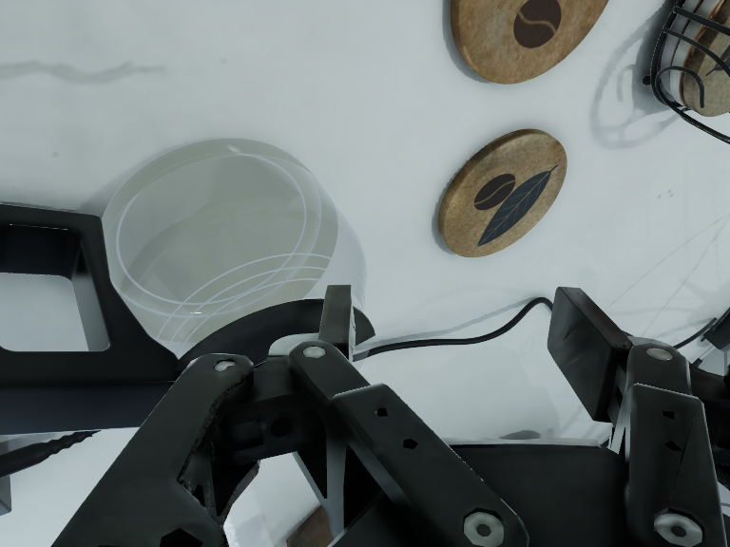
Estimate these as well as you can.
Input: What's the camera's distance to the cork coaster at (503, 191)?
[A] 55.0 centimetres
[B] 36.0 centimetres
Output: B
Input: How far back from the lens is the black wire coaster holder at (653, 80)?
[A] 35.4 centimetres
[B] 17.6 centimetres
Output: A
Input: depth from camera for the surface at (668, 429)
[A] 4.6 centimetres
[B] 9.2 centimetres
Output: B
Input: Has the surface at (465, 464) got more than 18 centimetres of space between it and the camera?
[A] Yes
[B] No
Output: B
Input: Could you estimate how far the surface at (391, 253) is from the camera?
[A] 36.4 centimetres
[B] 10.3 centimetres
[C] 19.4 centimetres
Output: A
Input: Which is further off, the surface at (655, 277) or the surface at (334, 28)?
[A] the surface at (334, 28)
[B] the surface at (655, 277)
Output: B
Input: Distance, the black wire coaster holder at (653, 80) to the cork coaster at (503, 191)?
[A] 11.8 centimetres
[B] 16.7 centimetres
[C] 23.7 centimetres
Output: A
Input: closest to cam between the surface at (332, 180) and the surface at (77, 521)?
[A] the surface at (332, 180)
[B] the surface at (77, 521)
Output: B
